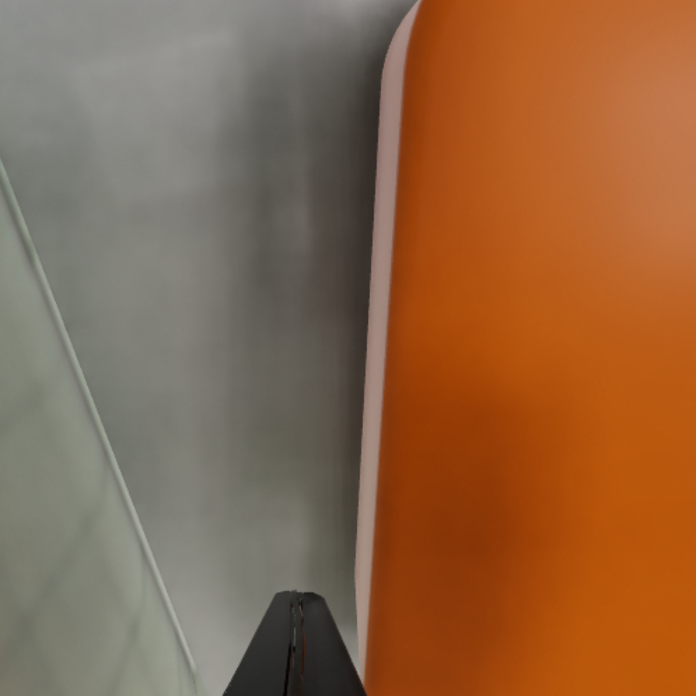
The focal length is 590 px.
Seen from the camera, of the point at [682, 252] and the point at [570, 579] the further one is the point at [570, 579].
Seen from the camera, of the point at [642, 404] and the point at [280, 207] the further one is the point at [280, 207].
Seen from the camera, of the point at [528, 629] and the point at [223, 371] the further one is the point at [223, 371].
